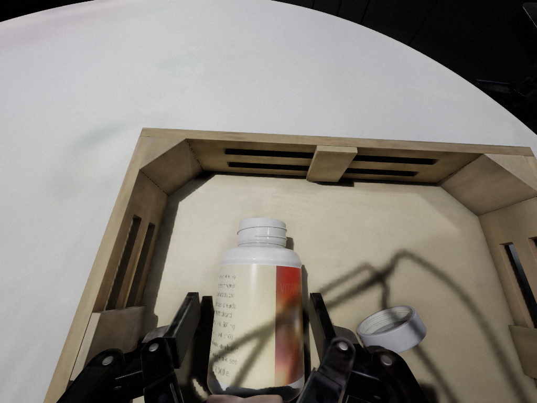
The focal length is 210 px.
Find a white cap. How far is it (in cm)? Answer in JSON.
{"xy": [397, 335], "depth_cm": 12.0}
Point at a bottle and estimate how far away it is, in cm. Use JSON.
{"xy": [270, 271], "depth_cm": 11.7}
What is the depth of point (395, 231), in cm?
18.2
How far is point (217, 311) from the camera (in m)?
0.12
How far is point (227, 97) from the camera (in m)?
0.24
